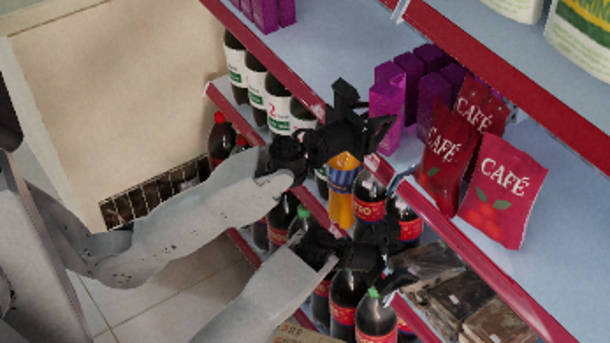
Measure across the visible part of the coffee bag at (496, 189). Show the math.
Physical span: about 11.0 cm
Edges: (471, 181), (534, 203)
Span in pixels = sqrt((534 - 471)^2 + (203 - 181)^2) = 67 px
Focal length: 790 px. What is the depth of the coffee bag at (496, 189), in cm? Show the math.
Depth = focal length * physical span / span in pixels = 790 * 11.0 / 67 = 129.7 cm
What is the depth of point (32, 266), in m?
1.081
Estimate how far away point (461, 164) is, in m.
1.297
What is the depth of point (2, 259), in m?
1.048
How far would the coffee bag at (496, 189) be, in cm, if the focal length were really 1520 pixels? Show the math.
Depth = focal length * physical span / span in pixels = 1520 * 11.0 / 67 = 249.6 cm
